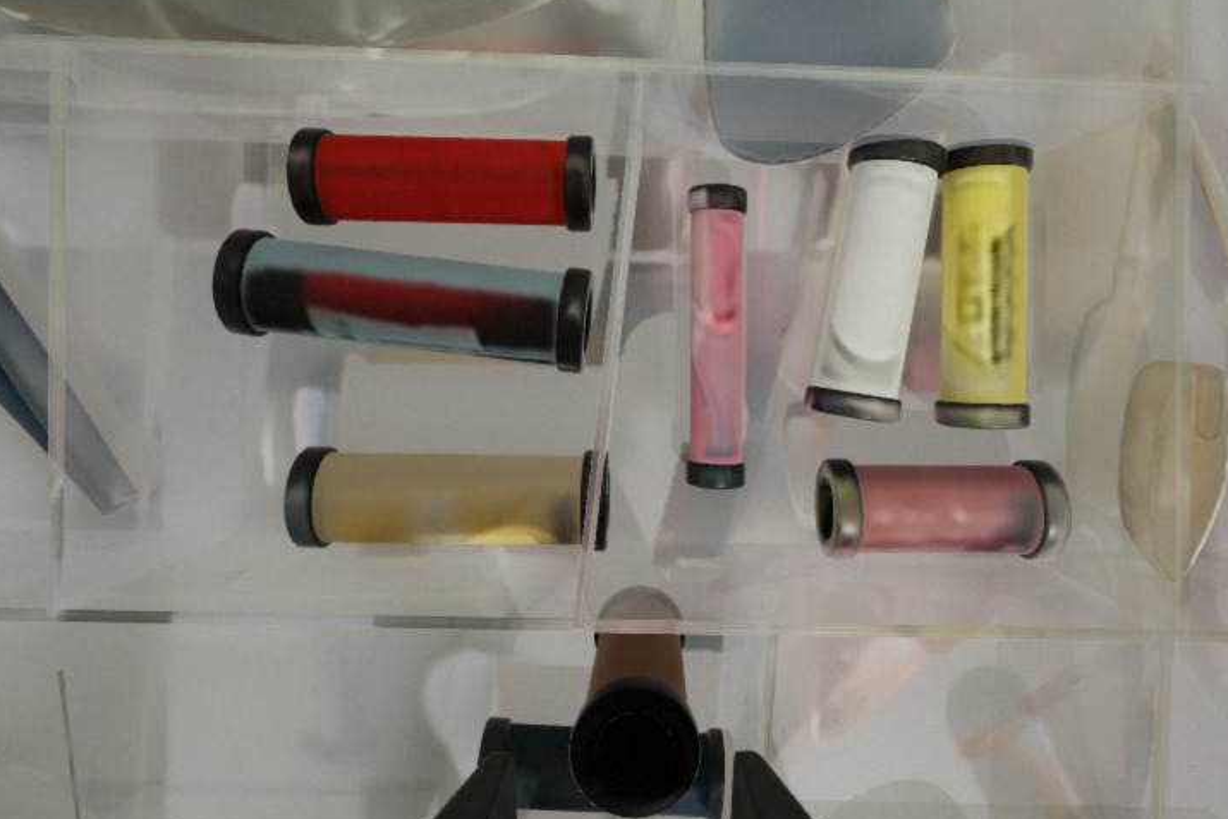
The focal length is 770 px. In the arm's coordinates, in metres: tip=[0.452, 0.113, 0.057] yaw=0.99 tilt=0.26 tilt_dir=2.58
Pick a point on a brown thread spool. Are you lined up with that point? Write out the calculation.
Brown thread spool: pixel (631, 708)
Where the gripper would land: (627, 696)
Gap right in the image ≈ 0.000 m
Gap up in the image ≈ 0.007 m
Image right, in the arm's axes = (cos(yaw), sin(yaw)) = (cos(0.99), sin(0.99)) = (0.549, 0.836)
Image up, in the arm's axes = (-sin(yaw), cos(yaw)) = (-0.836, 0.549)
Move = gap right * image right + gap up * image up = 0.000 * (0.549, 0.836) + 0.007 * (-0.836, 0.549) = (-0.006, 0.004) m
Goal = tip + move = (0.452, 0.113) + (-0.006, 0.004) = (0.446, 0.117) m
Length of the move = sqrt((-0.006)^2 + 0.004^2) = 0.007 m
Lined up (within 0.02 m)? 0.007 < 0.02, so yes
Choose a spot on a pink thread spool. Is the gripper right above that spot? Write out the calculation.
Pink thread spool: pixel (871, 512)
Where the gripper would land: (627, 696)
Gap right in the image ≈ 0.044 m
Gap up in the image ≈ 0.028 m
Image right, in the arm's axes = (cos(yaw), sin(yaw)) = (cos(0.99), sin(0.99)) = (0.549, 0.836)
Image up, in the arm's axes = (-sin(yaw), cos(yaw)) = (-0.836, 0.549)
Move = gap right * image right + gap up * image up = 0.044 * (0.549, 0.836) + 0.028 * (-0.836, 0.549) = (0.001, 0.052) m
Goal = tip + move = (0.452, 0.113) + (0.001, 0.052) = (0.453, 0.165) m
Length of the move = sqrt(0.001^2 + 0.052^2) = 0.052 m
Lined up (within 0.02 m)? 0.052 >= 0.02, so no
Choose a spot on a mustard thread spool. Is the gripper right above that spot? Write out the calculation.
Mustard thread spool: pixel (334, 514)
Where the gripper would land: (627, 696)
Gap right in the image ≈ -0.054 m
Gap up in the image ≈ 0.026 m
Image right, in the arm's axes = (cos(yaw), sin(yaw)) = (cos(0.99), sin(0.99)) = (0.549, 0.836)
Image up, in the arm's axes = (-sin(yaw), cos(yaw)) = (-0.836, 0.549)
Move = gap right * image right + gap up * image up = -0.054 * (0.549, 0.836) + 0.026 * (-0.836, 0.549) = (-0.051, -0.031) m
Goal = tip + move = (0.452, 0.113) + (-0.051, -0.031) = (0.401, 0.082) m
Length of the move = sqrt((-0.051)^2 + (-0.031)^2) = 0.060 m
Lined up (within 0.02 m)? 0.060 >= 0.02, so no
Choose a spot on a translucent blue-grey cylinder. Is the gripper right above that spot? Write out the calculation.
Translucent blue-grey cylinder: pixel (536, 303)
Where the gripper would land: (627, 696)
Gap right in the image ≈ -0.018 m
Gap up in the image ≈ 0.066 m
Image right, in the arm's axes = (cos(yaw), sin(yaw)) = (cos(0.99), sin(0.99)) = (0.549, 0.836)
Image up, in the arm's axes = (-sin(yaw), cos(yaw)) = (-0.836, 0.549)
Move = gap right * image right + gap up * image up = -0.018 * (0.549, 0.836) + 0.066 * (-0.836, 0.549) = (-0.065, 0.021) m
Goal = tip + move = (0.452, 0.113) + (-0.065, 0.021) = (0.387, 0.134) m
Length of the move = sqrt((-0.065)^2 + 0.021^2) = 0.068 m
Lined up (within 0.02 m)? 0.068 >= 0.02, so no
